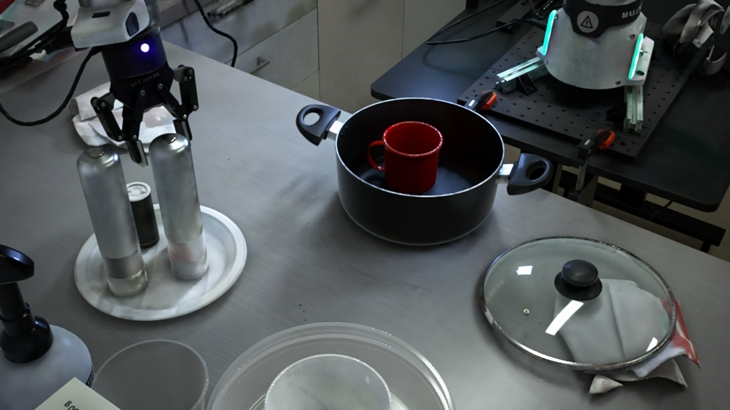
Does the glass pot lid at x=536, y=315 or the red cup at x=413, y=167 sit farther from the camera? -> the red cup
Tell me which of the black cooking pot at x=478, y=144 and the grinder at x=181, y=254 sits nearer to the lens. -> the grinder
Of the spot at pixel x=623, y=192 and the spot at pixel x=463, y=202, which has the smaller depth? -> the spot at pixel x=463, y=202
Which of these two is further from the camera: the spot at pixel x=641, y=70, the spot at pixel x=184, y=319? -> the spot at pixel x=641, y=70
